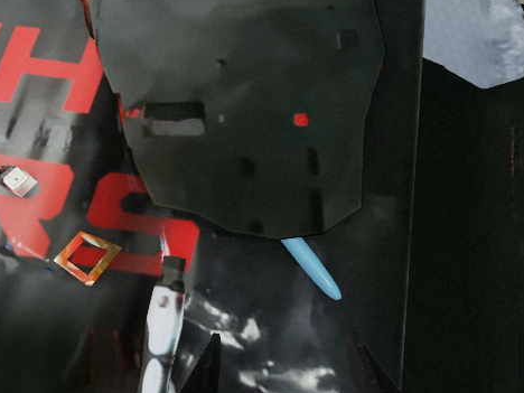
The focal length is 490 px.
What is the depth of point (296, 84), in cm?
25.9
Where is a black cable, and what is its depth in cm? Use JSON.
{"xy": [16, 177], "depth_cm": 24.8}
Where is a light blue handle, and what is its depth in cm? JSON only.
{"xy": [312, 268], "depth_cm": 22.6}
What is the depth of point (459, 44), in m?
0.35
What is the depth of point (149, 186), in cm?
23.4
